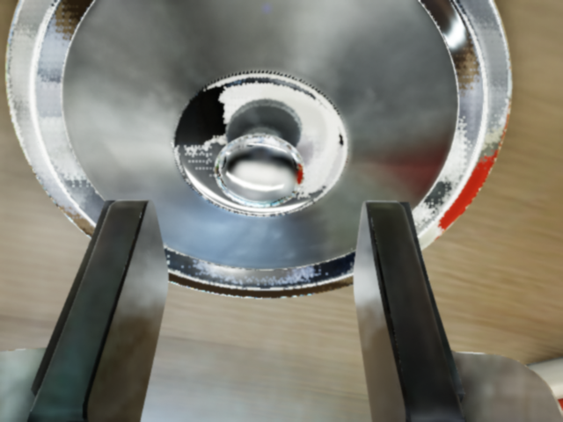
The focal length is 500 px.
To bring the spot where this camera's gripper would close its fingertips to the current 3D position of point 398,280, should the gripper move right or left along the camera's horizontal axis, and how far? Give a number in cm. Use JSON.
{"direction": "right", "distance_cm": 2.0}

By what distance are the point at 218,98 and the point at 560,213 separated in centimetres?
8.5

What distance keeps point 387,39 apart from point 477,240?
0.060 metres

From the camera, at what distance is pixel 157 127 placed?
9.8 centimetres

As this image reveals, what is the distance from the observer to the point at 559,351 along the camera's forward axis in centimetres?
15.8

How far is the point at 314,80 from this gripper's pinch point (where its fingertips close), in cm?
3.0

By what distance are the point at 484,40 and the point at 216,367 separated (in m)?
0.126

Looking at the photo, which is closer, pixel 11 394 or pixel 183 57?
pixel 11 394

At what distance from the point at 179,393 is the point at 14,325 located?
6.0cm

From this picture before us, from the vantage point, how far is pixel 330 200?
111mm

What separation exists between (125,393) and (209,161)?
5.0 centimetres

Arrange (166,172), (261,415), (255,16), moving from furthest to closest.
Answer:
(261,415)
(166,172)
(255,16)

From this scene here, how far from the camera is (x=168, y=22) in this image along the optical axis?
0.282 ft

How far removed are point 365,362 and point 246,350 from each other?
8.4 centimetres

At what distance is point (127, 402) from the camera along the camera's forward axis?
0.069 metres

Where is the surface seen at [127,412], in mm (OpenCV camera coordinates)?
(-21, 28, 70)

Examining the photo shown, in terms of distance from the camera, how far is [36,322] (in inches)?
5.81

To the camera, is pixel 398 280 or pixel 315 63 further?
pixel 315 63

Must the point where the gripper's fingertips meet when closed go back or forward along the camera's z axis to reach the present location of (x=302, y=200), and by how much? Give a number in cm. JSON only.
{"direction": "forward", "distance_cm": 2.1}

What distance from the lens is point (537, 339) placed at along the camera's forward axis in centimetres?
15.4

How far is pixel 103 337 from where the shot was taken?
6.1 cm

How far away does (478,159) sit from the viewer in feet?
0.341

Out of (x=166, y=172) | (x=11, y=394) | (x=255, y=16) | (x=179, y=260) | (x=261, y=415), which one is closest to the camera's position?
(x=11, y=394)

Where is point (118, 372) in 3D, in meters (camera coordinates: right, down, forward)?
(-0.021, 0.021, 0.066)

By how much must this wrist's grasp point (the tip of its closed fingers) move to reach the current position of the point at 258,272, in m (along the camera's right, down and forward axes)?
(-0.002, 0.012, 0.043)

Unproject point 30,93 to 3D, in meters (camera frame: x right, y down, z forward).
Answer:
(-0.047, -0.022, 0.094)

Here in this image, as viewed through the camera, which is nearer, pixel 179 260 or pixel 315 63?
pixel 315 63
